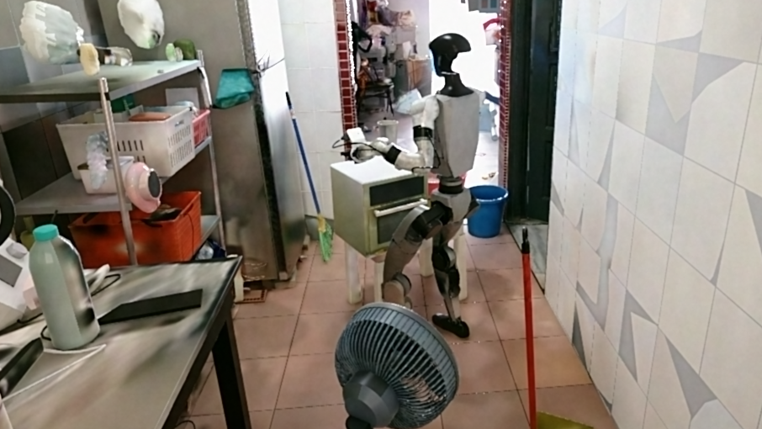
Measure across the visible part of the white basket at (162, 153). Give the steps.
Physical size: about 27.0 cm
Edge pixels: (118, 143), (194, 140)
Size in the image = sqrt((194 - 118)^2 + (143 - 140)^2) = 76 px
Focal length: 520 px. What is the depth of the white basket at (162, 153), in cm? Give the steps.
Distance = focal length * physical size / size in the image = 520 * 27.0 / 76 = 184.7 cm
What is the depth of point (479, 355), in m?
2.15
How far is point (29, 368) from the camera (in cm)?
96.6
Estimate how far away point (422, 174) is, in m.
1.65
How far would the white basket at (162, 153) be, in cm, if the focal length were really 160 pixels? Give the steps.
Distance = focal length * physical size / size in the image = 160 * 27.0 / 76 = 56.8 cm
